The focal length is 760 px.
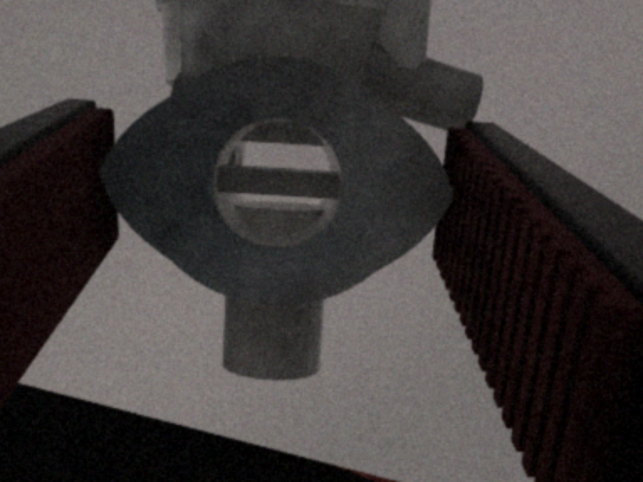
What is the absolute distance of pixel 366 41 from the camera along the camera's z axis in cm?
12.0

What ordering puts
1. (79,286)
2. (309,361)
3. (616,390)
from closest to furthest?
(616,390) < (79,286) < (309,361)

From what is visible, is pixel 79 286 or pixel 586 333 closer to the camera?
pixel 586 333

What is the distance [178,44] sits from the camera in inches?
4.83

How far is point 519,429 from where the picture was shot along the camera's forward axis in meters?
0.07

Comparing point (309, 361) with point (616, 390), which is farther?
point (309, 361)

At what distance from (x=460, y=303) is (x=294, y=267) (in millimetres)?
25

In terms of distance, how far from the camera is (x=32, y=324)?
0.277ft

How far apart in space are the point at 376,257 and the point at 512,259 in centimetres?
3.5

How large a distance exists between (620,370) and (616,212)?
2.4 cm

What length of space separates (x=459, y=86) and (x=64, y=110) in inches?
2.33

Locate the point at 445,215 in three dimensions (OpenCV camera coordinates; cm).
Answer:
(1.9, -0.4, 11.8)

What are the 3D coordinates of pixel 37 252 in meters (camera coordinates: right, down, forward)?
(-0.032, 0.001, 0.085)

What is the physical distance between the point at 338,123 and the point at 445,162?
2.0 cm

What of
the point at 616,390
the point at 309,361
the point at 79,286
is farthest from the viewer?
the point at 309,361

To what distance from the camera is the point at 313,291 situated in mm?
114

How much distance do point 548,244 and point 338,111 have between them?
0.05 meters

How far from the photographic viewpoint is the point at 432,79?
4.72 inches

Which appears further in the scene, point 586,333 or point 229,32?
point 229,32

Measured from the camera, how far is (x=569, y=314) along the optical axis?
0.206ft

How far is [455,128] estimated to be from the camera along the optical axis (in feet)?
0.39

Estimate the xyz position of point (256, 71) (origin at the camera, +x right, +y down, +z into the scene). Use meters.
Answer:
(-0.009, -0.024, 0.110)

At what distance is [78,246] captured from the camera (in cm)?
10.1
